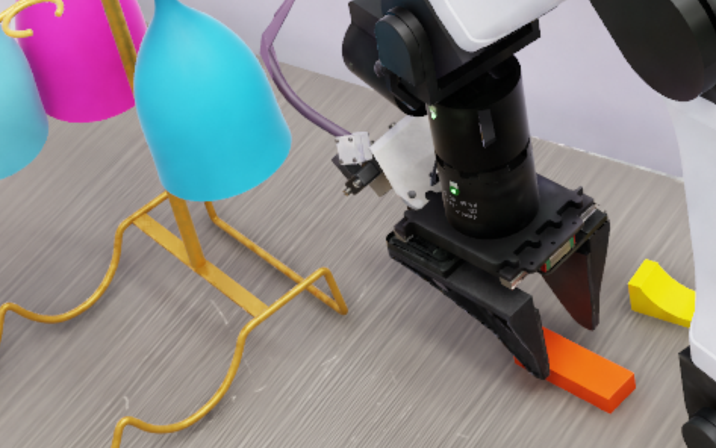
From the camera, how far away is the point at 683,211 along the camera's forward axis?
1342mm

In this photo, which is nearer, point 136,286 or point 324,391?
point 324,391

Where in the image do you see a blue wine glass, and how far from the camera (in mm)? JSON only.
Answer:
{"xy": [212, 135], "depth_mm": 1141}

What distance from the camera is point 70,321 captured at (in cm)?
137.6

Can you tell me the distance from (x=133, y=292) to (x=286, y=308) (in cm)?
11.4

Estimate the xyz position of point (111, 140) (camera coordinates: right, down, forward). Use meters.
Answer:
(-0.186, -0.063, 1.514)

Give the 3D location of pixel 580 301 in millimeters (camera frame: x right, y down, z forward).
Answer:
(138, 48, 1245)

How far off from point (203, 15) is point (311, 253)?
284 mm

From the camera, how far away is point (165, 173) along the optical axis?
46.18 inches

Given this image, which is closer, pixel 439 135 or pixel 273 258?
pixel 439 135

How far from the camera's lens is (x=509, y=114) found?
112.7 centimetres

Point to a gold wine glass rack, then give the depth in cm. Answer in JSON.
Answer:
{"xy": [174, 245], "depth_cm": 134.0}

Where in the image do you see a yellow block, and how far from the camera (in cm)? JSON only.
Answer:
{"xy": [665, 292], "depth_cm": 127.2}

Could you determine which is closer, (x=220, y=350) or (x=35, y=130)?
(x=35, y=130)

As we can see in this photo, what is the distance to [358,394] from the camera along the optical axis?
4.186ft

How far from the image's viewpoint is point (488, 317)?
4.047 ft

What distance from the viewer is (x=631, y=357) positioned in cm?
125.4

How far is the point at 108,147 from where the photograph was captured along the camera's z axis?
1.508 metres

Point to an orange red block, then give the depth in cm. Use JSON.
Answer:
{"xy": [603, 377], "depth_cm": 122.8}

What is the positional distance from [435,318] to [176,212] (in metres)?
0.182

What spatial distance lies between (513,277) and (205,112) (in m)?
0.204
